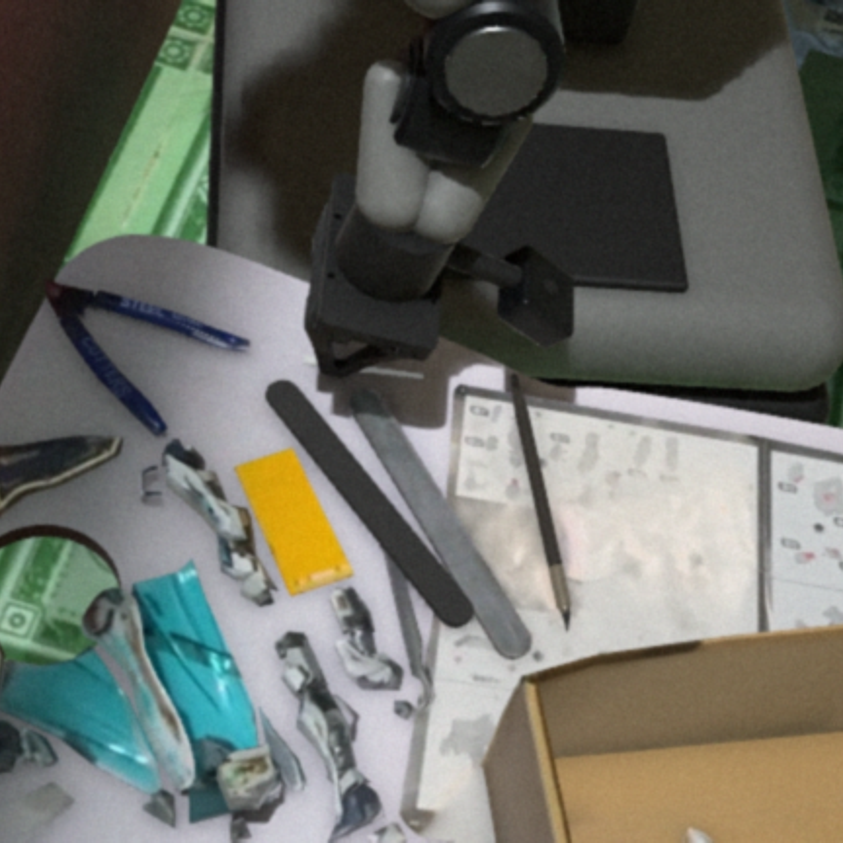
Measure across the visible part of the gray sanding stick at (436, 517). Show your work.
Real span ~ 18.4 cm
Opposite edges: (358, 390), (522, 657)
Apparent span = sqrt((522 - 358)**2 + (657 - 390)**2) = 313 px
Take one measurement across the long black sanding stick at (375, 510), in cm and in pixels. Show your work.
Real span ~ 18.2 cm
Opposite edges: (273, 382), (466, 624)
Apparent span = sqrt((466 - 273)**2 + (624 - 382)**2) = 310 px
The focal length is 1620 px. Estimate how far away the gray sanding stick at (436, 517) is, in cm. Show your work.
Depth = focal length * real span / apparent span = 1620 * 18.4 / 313 = 95.2 cm
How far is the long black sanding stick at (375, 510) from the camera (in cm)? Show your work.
Depth = focal length * real span / apparent span = 1620 * 18.2 / 310 = 95.1 cm
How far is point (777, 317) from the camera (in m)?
1.18
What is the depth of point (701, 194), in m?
1.23
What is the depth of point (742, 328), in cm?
117.5
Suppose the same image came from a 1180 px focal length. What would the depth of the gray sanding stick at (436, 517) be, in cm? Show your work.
Depth = focal length * real span / apparent span = 1180 * 18.4 / 313 = 69.4 cm
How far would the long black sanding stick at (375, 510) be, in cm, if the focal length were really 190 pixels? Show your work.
Depth = focal length * real span / apparent span = 190 * 18.2 / 310 = 11.2 cm
